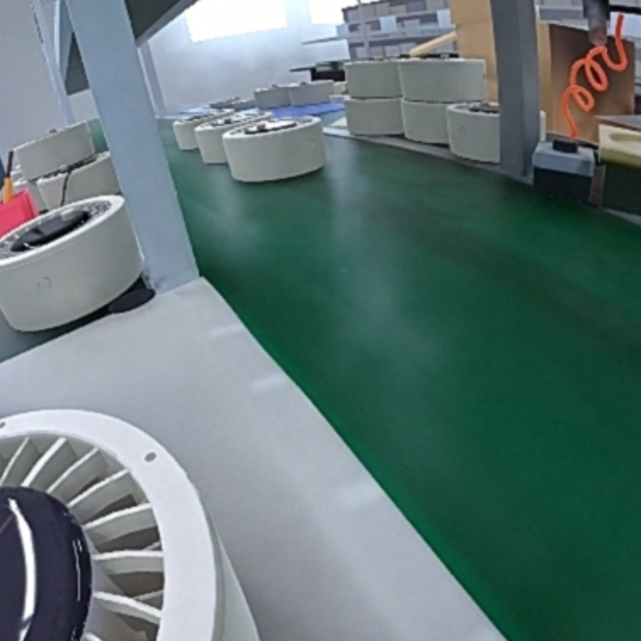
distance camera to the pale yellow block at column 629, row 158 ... 0.39 m
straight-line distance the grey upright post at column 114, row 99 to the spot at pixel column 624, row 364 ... 0.36 m
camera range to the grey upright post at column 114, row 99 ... 0.27 m
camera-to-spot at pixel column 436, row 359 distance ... 0.25 m
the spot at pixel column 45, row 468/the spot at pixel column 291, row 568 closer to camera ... the spot at pixel column 45, row 468
